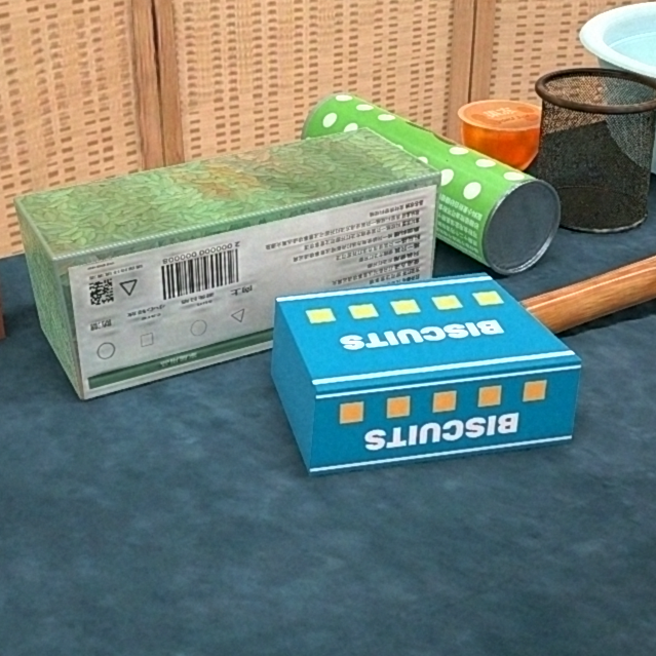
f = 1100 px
<question>Figure out the length of the mesh pen holder near (580, 211). Answer in millimeters.</question>
<answer>approx. 133 millimetres</answer>
<question>Figure out the length of the blue snack box near (420, 343). Answer in millimeters.</question>
<answer>approx. 164 millimetres</answer>
<question>How wide is the mesh pen holder near (580, 211), so I know how far to open the claw? Answer in millimeters.</question>
<answer>approx. 90 millimetres</answer>
<question>Let me check the distance from the blue snack box near (420, 343) to the mesh pen holder near (580, 211). Answer in millimeters.</question>
<answer>approx. 290 millimetres</answer>
<question>Estimate the distance between the camera and the mesh pen holder near (580, 211). Answer in millimeters.</question>
<answer>approx. 819 millimetres</answer>
